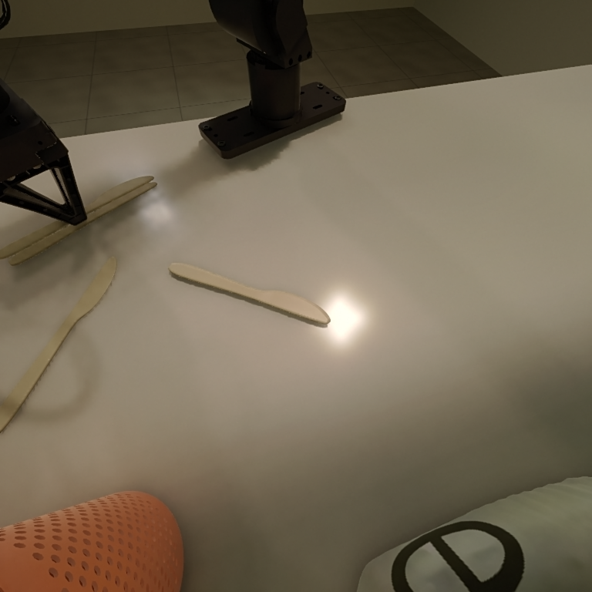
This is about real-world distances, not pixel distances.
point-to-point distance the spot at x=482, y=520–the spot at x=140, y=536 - 7.3 in
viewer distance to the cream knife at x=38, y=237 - 9.5 in
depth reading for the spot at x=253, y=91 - 11.9 in
